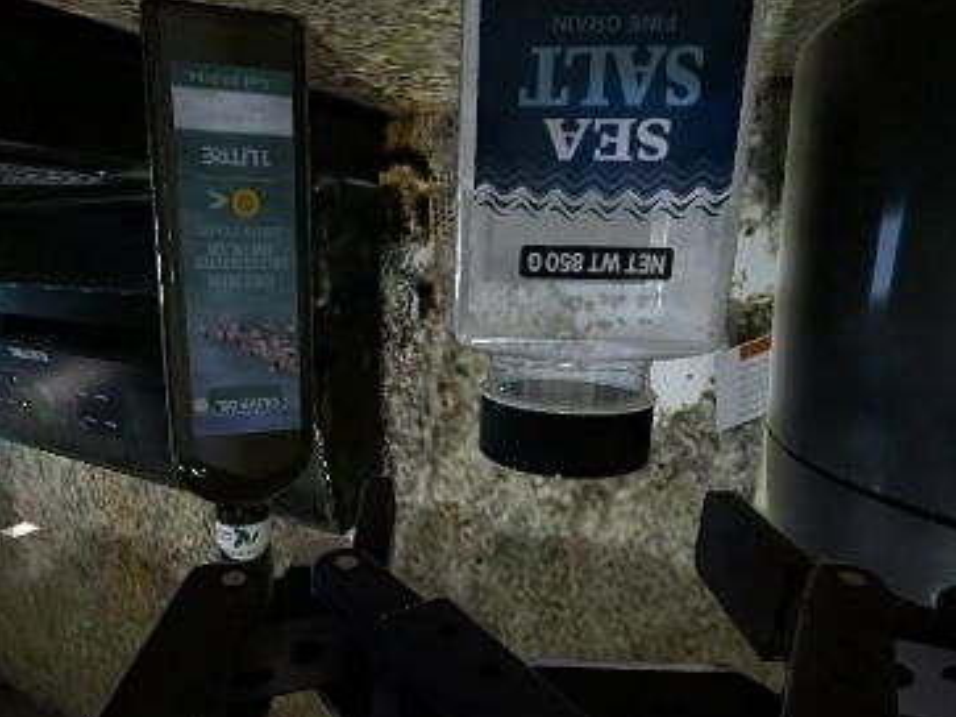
* **gripper move toward the spot at pixel (562, 90):** 0 inches to the right, then 4 inches up, then 1 inch forward.
* **gripper move toward the dark glass bottle at (214, 162):** 5 inches to the left, then 3 inches up, then 7 inches forward.
* **gripper move toward the small white container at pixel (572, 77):** 0 inches to the right, then 4 inches up, then 1 inch forward.
